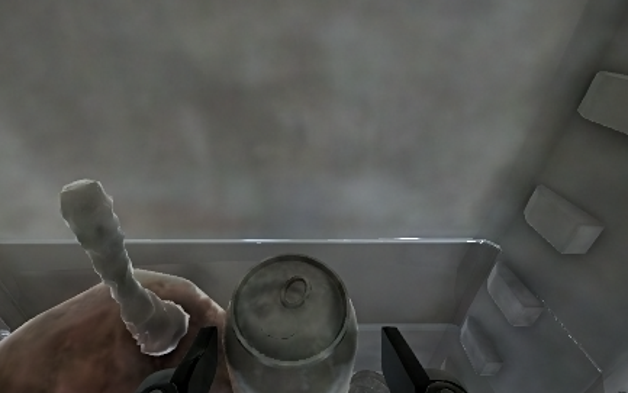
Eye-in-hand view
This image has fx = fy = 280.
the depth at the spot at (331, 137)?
About 15.0 centimetres from the camera.
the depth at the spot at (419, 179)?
About 17.2 centimetres from the camera.
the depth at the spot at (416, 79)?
About 13.5 centimetres from the camera.
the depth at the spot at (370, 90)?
About 13.6 centimetres from the camera.
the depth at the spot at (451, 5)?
About 11.6 centimetres from the camera.
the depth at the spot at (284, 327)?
About 12.4 centimetres from the camera.
